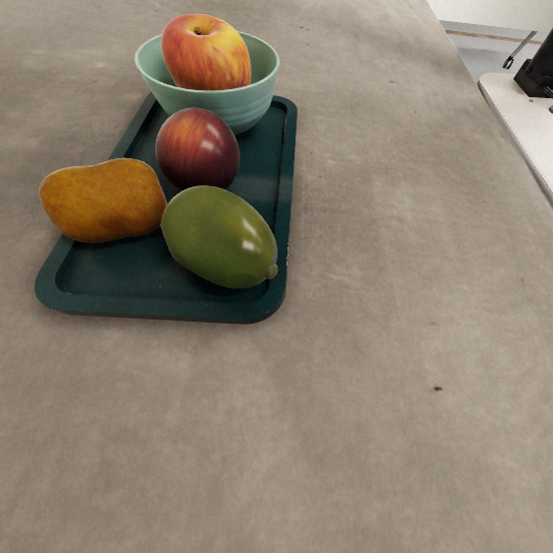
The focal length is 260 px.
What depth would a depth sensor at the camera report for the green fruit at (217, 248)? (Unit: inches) Around 5.7 in.
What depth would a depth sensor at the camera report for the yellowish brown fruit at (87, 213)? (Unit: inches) Around 6.4 in.
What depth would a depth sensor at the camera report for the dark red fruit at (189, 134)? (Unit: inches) Around 7.1 in.
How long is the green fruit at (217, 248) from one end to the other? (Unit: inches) My estimate is 3.0 in.
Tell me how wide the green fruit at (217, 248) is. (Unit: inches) Roughly 2.1 in.
